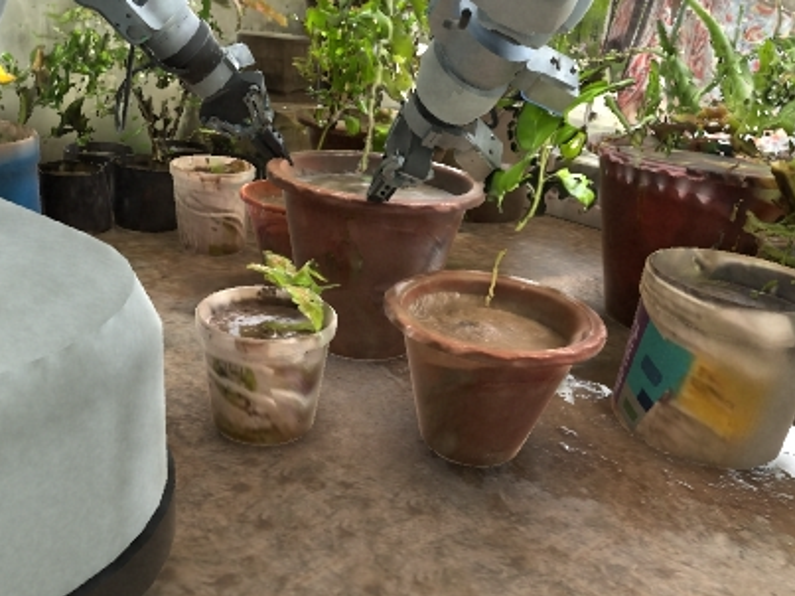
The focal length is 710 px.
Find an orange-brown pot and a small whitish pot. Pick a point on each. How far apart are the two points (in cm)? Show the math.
Orange-brown pot: at (468, 328), depth ≈ 73.1 cm
Small whitish pot: at (271, 405), depth ≈ 69.2 cm
Difference across the image ≈ 21.1 cm
Depth difference = 73.1 − 69.2 = 3.9 cm
Distance = √(difference across the image² + depth difference²) = √(21.1² + 3.9²) = 21.5 cm
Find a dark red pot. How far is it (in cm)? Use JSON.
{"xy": [786, 192], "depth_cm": 85.5}
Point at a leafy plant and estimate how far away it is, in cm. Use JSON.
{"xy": [56, 60], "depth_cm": 114.6}
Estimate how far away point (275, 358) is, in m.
0.663
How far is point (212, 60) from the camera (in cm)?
78.8
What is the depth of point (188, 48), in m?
0.765
